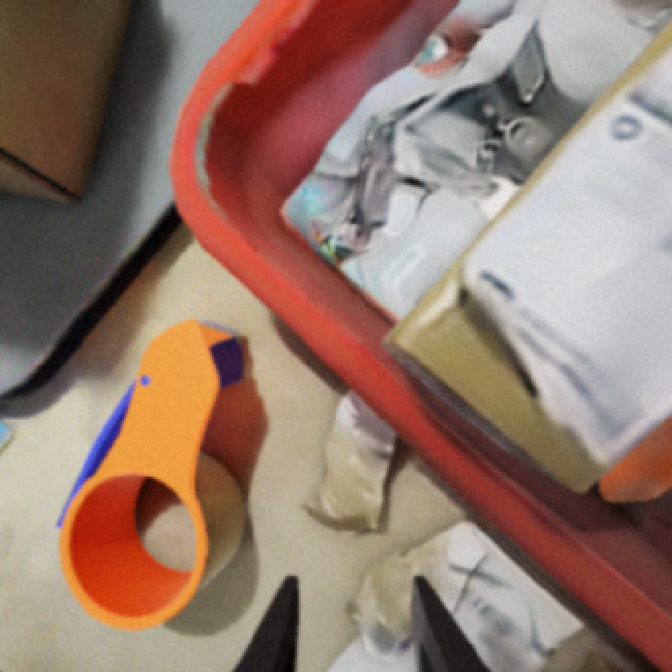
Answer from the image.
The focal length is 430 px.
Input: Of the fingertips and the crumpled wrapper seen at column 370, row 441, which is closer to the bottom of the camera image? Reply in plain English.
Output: The fingertips are nearer the bottom of the camera image than the crumpled wrapper seen at column 370, row 441.
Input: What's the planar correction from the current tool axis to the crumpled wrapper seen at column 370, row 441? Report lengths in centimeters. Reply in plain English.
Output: To center the crumpled wrapper seen at column 370, row 441 on the tool axis, the gripper moves 1.3 centimetres to the right and 2.8 centimetres down.
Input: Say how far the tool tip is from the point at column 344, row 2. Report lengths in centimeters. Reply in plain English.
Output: The gap from the gripper tips to the point at column 344, row 2 is around 24.6 centimetres.
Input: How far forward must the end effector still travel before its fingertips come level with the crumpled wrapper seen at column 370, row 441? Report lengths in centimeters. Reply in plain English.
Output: Projected onto the approach axis, the distance from the fingertips to the crumpled wrapper seen at column 370, row 441 comes to 11.4 centimetres.
